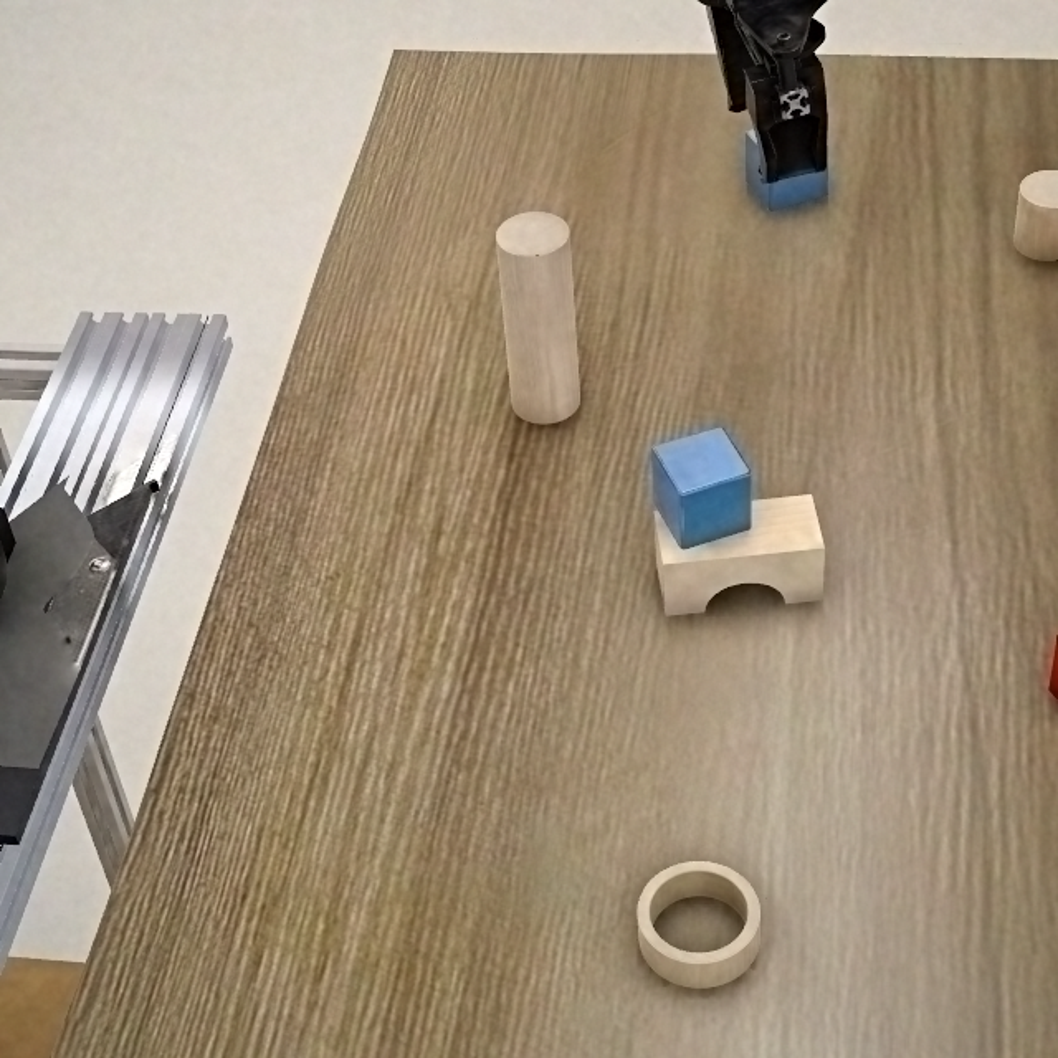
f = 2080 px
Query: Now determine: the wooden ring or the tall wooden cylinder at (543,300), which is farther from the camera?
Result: The tall wooden cylinder
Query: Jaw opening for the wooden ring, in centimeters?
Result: 4.0 centimetres
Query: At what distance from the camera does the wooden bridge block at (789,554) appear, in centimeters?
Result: 78.5 centimetres
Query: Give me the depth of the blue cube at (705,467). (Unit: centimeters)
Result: 77.7 centimetres
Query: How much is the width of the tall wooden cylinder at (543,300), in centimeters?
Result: 2.9 centimetres
